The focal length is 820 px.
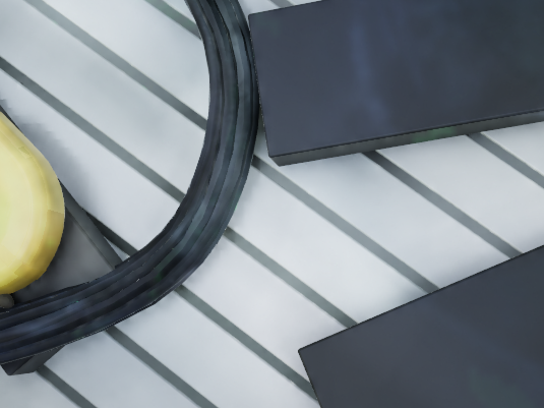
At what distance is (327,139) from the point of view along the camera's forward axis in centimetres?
31.2

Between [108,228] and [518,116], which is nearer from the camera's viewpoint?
[518,116]

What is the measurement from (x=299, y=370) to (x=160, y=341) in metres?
0.058

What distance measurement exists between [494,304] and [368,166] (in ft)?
0.250

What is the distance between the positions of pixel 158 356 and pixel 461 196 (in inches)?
5.40

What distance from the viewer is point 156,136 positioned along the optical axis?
34.8 cm

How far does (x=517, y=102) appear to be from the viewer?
301 mm

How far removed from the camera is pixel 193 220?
320 mm

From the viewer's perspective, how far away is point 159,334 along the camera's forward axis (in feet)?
1.103

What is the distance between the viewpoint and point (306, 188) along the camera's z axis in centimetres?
33.3

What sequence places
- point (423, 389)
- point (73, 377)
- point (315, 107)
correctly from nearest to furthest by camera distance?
point (423, 389) → point (315, 107) → point (73, 377)

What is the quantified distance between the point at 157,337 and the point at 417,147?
130 mm

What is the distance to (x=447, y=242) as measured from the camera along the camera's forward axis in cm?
32.0

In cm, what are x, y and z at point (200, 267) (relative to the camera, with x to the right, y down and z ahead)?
(-2.9, 2.6, 33.7)

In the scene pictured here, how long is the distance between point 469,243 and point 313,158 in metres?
0.070

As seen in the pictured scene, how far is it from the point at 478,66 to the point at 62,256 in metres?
0.175

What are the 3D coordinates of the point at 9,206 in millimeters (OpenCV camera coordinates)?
(-96, 1, 311)

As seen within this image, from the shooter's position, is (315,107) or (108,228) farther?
(108,228)

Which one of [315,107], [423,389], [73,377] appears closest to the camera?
[423,389]

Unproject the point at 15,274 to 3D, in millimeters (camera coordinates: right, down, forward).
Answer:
(-93, 26, 309)

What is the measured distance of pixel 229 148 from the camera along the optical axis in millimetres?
322

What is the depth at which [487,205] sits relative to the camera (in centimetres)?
31.9

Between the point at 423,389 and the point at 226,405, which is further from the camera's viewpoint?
the point at 226,405
